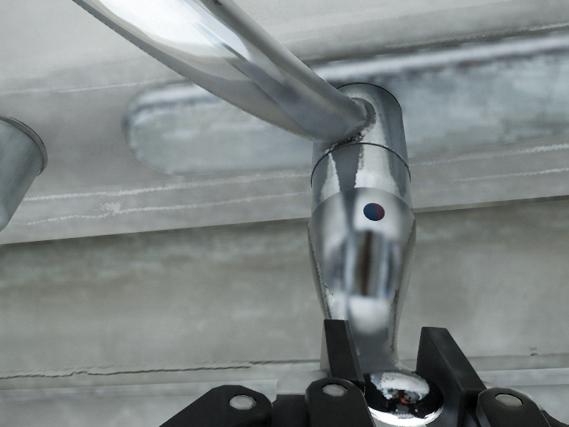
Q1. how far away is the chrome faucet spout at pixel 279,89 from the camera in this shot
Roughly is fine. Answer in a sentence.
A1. It's 19 cm away.

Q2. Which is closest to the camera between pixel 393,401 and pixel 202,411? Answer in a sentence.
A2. That's pixel 202,411.

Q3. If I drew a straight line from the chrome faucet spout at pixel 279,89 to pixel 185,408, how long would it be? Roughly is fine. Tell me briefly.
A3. Looks like 11 cm.

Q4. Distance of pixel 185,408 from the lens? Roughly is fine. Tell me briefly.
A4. About 11 cm from the camera.

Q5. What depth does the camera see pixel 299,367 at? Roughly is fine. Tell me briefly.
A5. 34 cm or so.

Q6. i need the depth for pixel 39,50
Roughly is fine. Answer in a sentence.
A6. Its depth is about 33 cm.

